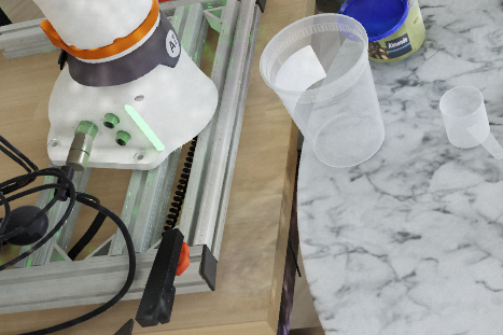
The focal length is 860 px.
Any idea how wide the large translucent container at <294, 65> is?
The large translucent container at <294, 65> has a width of 4 inches.
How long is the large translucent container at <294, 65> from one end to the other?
In the real world, the longest dimension of the large translucent container at <294, 65> is about 6 inches.
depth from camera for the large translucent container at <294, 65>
Measured from the camera, the large translucent container at <294, 65> is 37 inches away.
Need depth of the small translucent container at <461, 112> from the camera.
The range from the camera to the small translucent container at <461, 112> is 38 inches.
